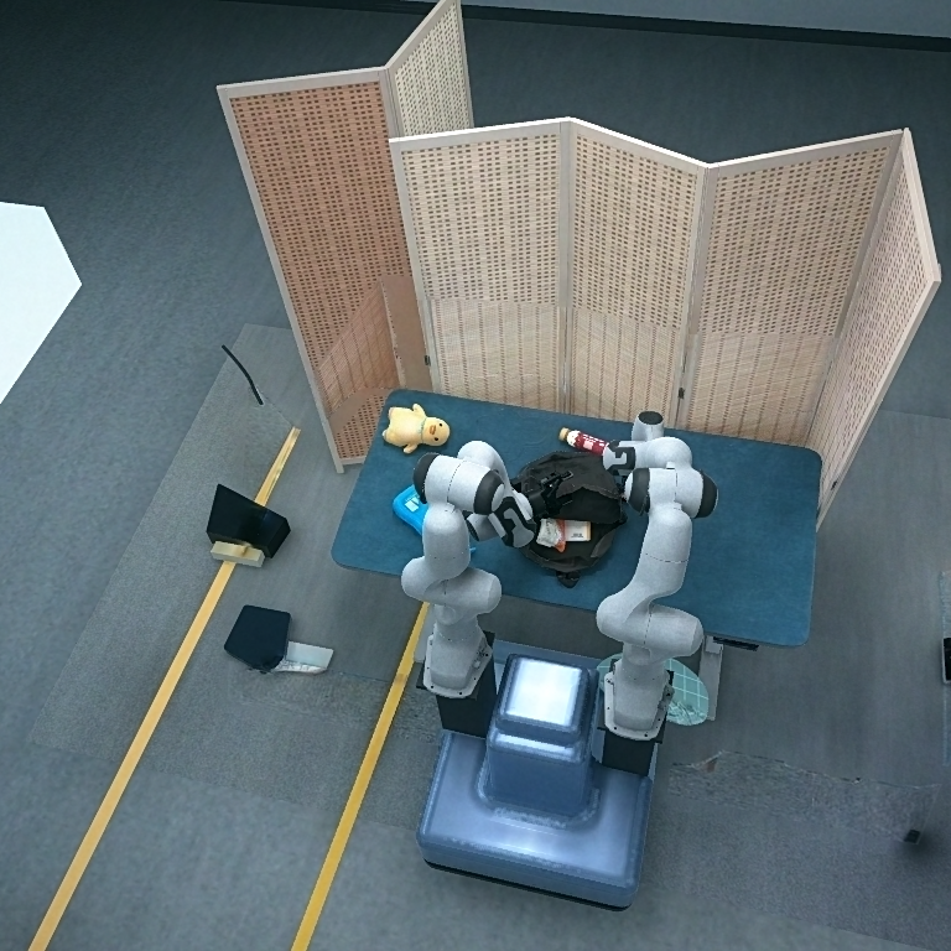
Q1. The black angular box at pixel [234, 525], length end to end in m?
A1. 0.31 meters

Q2. Confirm or deny: the dark square slab at pixel [269, 653] is wider than 0.35 meters. Answer yes or no.
A2. no

Q3. Which sits in front relative to the camera, the black angular box at pixel [234, 525] or the yellow plush toy at pixel [404, 419]?
A3. the yellow plush toy

Q4. What is the width of the black angular box at pixel [234, 525] in m?
A4. 0.19 meters

